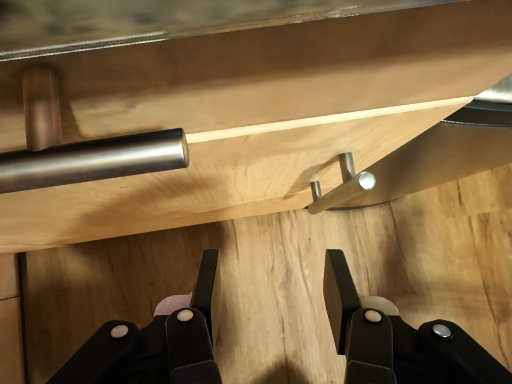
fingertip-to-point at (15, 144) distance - 0.117 m
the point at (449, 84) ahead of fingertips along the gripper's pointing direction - 0.028 m
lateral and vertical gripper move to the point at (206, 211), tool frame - left 0.074 m / down 0.142 m
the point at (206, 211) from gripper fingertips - 0.372 m
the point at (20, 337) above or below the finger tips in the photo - below
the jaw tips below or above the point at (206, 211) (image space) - below
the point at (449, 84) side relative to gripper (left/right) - right
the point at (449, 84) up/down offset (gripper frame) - up 0.072 m
